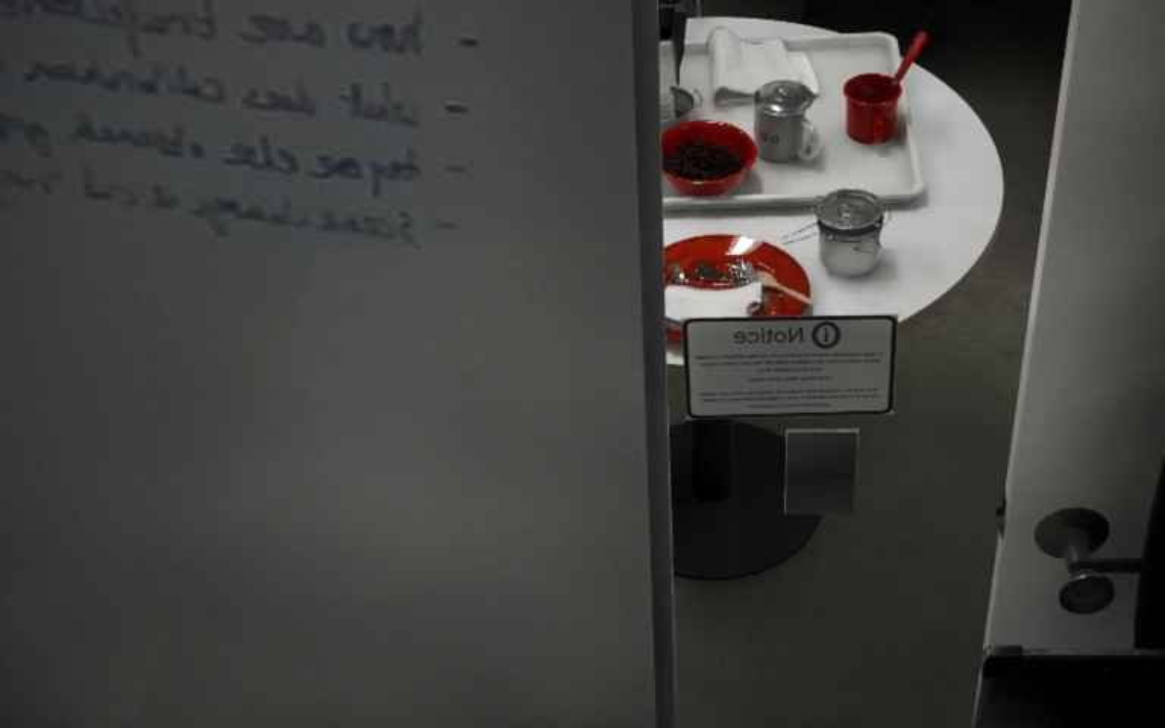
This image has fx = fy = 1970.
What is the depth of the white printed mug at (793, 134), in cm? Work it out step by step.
Real size: about 10.5 cm
Opposite edges: (754, 134), (818, 134)
Size in pixels = 818 - 754 = 64 px
Distance from the camera = focal length * real size / size in pixels = 1970 * 10.5 / 64 = 323.2 cm
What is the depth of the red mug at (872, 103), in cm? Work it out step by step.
Real size: about 11.8 cm
Opposite edges: (872, 72), (872, 144)
Size in pixels = 144 - 72 = 72 px
Distance from the camera = focal length * real size / size in pixels = 1970 * 11.8 / 72 = 322.9 cm
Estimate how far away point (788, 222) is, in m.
2.990
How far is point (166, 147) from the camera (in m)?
1.739
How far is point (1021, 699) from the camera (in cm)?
218.2
